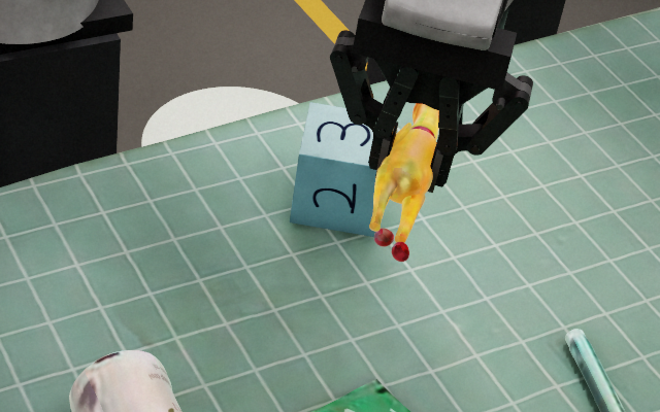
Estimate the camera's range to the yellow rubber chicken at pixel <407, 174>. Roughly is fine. About 97cm.
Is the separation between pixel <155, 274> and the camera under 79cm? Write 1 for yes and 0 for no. 0
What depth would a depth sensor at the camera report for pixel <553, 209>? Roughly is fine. Roughly 119cm.
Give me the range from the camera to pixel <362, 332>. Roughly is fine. About 106cm from the camera.
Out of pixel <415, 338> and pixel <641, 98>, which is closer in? The closer one is pixel <415, 338>.
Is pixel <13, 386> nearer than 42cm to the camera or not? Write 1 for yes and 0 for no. 0
